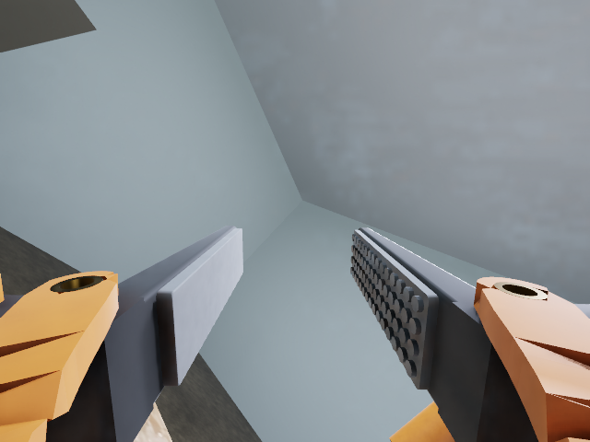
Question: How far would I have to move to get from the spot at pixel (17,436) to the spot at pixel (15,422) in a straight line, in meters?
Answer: It comes to 0.004 meters.

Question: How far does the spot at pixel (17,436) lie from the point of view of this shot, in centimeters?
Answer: Depth: 1.6 centimeters.

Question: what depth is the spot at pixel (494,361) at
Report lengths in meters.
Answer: Its depth is about 0.035 meters.

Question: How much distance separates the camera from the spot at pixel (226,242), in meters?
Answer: It's roughly 0.085 meters from the lens.

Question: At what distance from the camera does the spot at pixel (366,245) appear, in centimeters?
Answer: It's roughly 9.0 centimeters from the lens.

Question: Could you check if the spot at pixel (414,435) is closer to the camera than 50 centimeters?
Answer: yes

